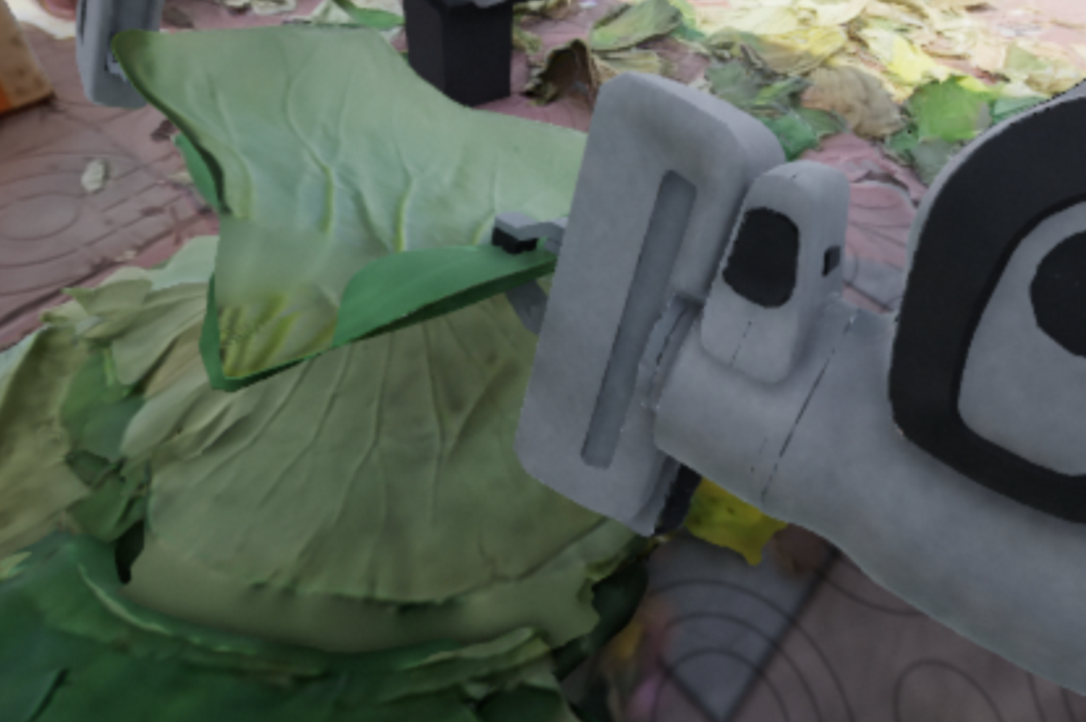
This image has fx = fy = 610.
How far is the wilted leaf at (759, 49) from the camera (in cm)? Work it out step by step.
Actual size ≈ 23.9 cm
Edges: (706, 40), (811, 59)
Size in the image = √((811 − 706)² + (59 − 40)²) = 107 px
Depth = focal length × actual size ÷ size in the image = 610 × 23.9 ÷ 107 = 136.3 cm
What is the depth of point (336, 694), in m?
0.417
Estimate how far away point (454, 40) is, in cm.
104.2
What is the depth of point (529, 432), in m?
0.302
